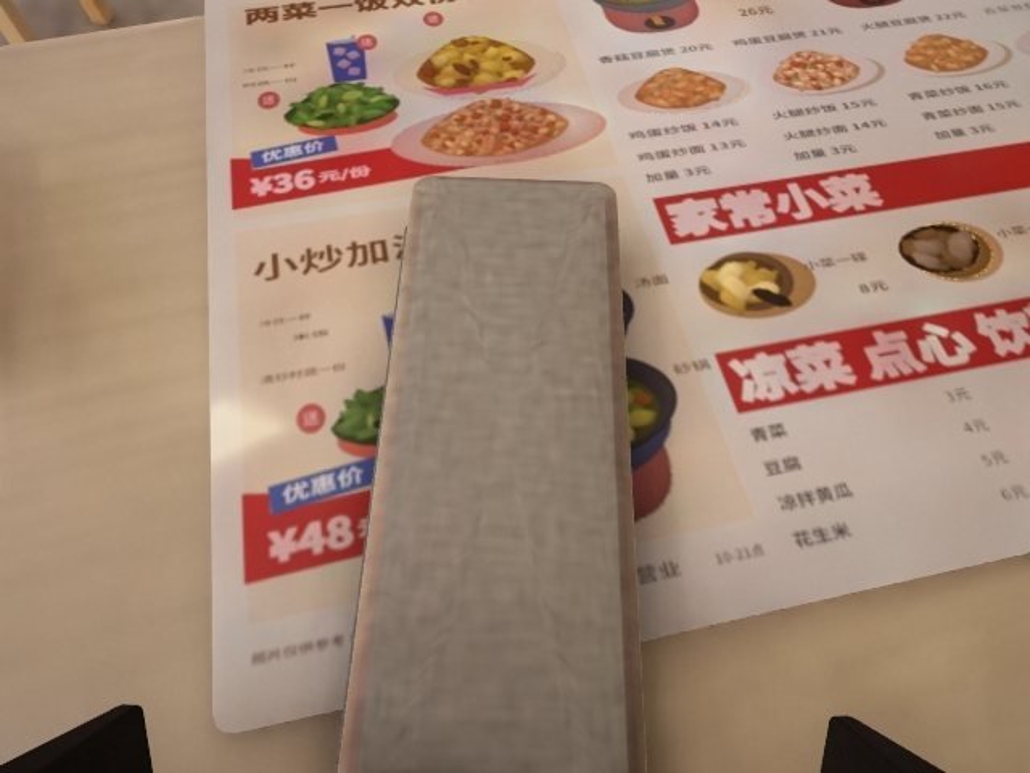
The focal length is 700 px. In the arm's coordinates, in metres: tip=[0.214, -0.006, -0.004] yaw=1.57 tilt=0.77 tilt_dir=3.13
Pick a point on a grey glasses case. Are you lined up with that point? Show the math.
Grey glasses case: pixel (485, 379)
Spot straight below the gripper: (489, 747)
Gap right in the picture ~ -0.003 m
Gap up in the picture ~ 0.078 m
Picture right, in the arm's axes = (cos(yaw), sin(yaw)) = (cos(1.57), sin(1.57)) = (0.001, 1.000)
Picture up, in the arm's axes = (-sin(yaw), cos(yaw)) = (-1.000, 0.001)
Move = gap right * picture right + gap up * picture up = -0.003 * (0.001, 1.000) + 0.078 * (-1.000, 0.001) = (-0.078, -0.003) m
Goal = tip + move = (0.214, -0.006) + (-0.078, -0.003) = (0.136, -0.009) m
Length of the move = sqrt((-0.078)**2 + (-0.003)**2) = 0.078 m
Lined up (within 0.02 m)? 0.078 >= 0.02, so no
